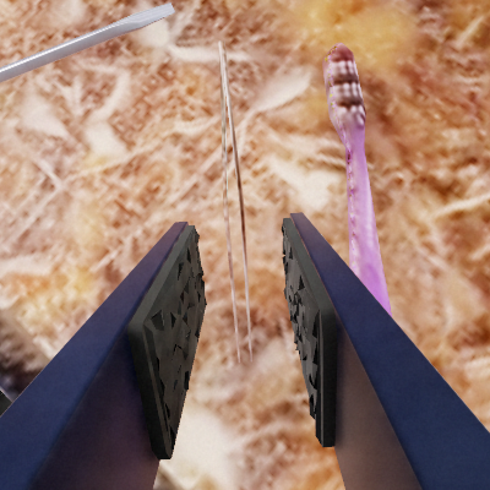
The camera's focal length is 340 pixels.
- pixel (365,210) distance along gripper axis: 0.020 m.
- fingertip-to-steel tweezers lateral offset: 0.008 m to the left.
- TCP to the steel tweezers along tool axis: 0.062 m.
